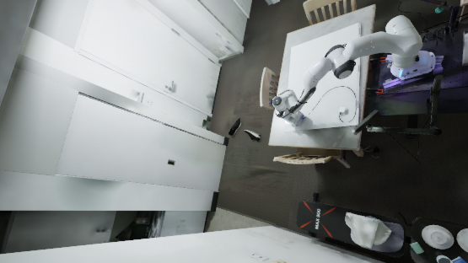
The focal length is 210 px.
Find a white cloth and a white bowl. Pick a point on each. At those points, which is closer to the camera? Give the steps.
White cloth: at (375, 232), depth ≈ 151.6 cm
White bowl: at (431, 236), depth ≈ 137.0 cm
Compare the depths: 137.0 < 151.6
Closer: white bowl
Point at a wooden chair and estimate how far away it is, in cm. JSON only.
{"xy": [267, 71], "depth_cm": 210.0}
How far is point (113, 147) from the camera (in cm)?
210.0
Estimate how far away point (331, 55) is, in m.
1.268
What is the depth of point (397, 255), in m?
1.506
